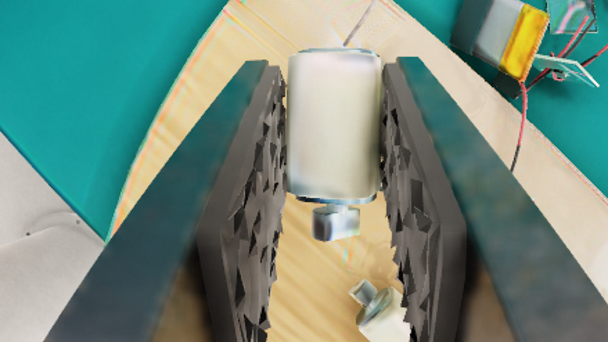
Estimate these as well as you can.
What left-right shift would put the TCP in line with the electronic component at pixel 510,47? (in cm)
right by 5.0
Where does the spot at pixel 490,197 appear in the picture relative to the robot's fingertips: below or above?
below
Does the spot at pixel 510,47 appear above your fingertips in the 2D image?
yes
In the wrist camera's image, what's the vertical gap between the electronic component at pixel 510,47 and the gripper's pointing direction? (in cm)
up by 0.1
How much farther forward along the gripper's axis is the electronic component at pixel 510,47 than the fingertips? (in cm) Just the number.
5.6
